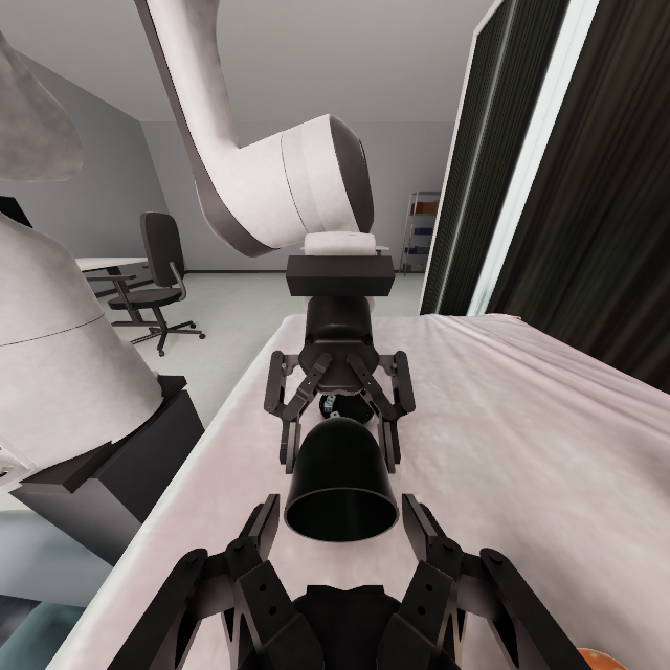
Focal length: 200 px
point (534, 130) to point (624, 89) depth separation: 154mm
farther object (point (50, 375) | point (203, 570)): point (50, 375)
closest to lens, point (174, 39) or point (135, 354): point (174, 39)
est. distance point (135, 354) to point (50, 375): 98mm
